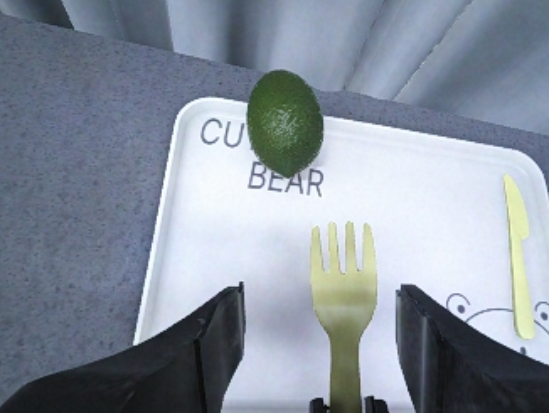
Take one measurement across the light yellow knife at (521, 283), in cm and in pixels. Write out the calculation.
Actual size ≈ 16.1 cm
Edge pixels: (514, 182), (525, 340)
Size in pixels = sqrt((525 - 514)^2 + (340 - 182)^2) = 158 px
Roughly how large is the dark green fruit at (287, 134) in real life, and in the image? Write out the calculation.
Actual size ≈ 8.0 cm
Edge pixels: (267, 72), (300, 171)
Size in pixels = sqrt((300 - 267)^2 + (171 - 72)^2) = 104 px
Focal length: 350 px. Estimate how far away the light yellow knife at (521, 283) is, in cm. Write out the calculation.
Distance = focal length * actual size / size in pixels = 350 * 16.1 / 158 = 35.7 cm
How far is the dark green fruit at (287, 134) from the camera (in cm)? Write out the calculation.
Distance = focal length * actual size / size in pixels = 350 * 8.0 / 104 = 26.9 cm
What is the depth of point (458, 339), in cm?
7.0
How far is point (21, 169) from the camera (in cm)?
27.7
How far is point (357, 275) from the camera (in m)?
0.145
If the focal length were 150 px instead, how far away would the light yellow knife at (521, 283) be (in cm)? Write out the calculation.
Distance = focal length * actual size / size in pixels = 150 * 16.1 / 158 = 15.3 cm
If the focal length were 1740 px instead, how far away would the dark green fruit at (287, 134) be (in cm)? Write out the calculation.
Distance = focal length * actual size / size in pixels = 1740 * 8.0 / 104 = 133.8 cm
